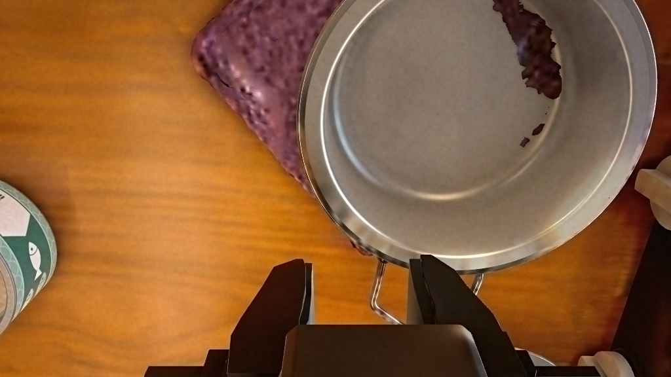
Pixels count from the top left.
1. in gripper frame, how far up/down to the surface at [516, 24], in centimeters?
up: 6.9 cm
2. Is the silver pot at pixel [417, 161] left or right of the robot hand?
right
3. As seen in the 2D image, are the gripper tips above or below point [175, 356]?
above
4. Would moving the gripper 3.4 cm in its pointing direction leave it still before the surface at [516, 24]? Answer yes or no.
yes
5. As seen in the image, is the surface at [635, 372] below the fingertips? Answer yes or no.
yes
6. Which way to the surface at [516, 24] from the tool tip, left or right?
right
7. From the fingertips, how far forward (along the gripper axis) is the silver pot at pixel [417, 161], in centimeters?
4.9 cm
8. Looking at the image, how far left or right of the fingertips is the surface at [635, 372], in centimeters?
right: 11.9 cm
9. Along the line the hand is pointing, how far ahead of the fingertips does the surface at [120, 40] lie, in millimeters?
60 mm
